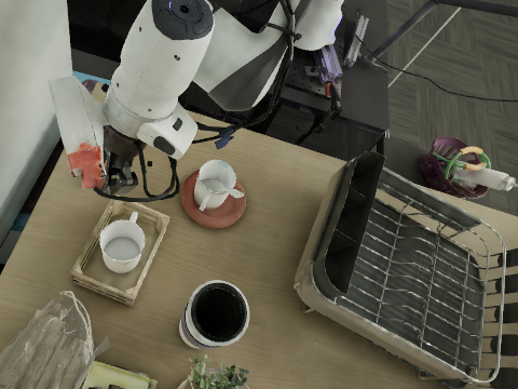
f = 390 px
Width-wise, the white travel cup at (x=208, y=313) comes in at 99 mm.
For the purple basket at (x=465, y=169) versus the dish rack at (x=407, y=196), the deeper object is the purple basket.
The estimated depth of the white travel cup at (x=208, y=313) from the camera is 688 mm.
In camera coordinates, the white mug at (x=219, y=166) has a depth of 770 mm.
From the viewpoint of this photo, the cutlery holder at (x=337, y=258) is 698 mm away.
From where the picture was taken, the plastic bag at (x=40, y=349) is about 536 mm away.
